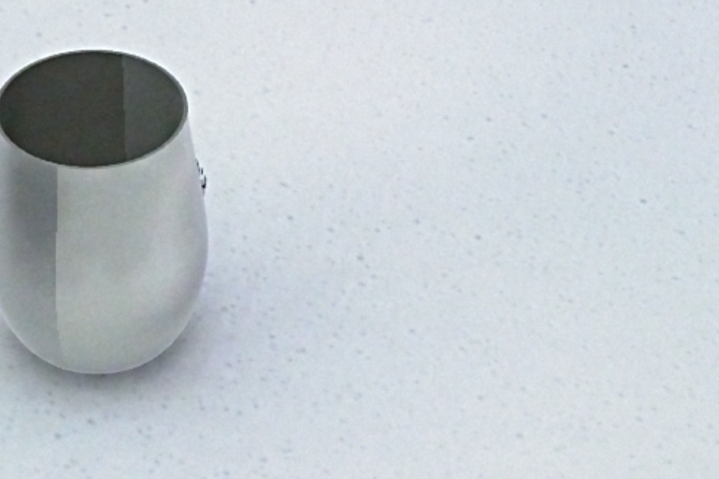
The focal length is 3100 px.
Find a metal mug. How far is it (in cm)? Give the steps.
Position in the image: (102, 276)
Endpoints: (96, 49), (96, 372)
Span in pixels = 372 - 49 = 323 px
Real span ≈ 12.5 cm
Depth = focal length × real span / span in pixels = 3100 × 12.5 / 323 = 120.0 cm
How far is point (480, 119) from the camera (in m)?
1.338
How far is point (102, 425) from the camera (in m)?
1.197
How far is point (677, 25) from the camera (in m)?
1.389
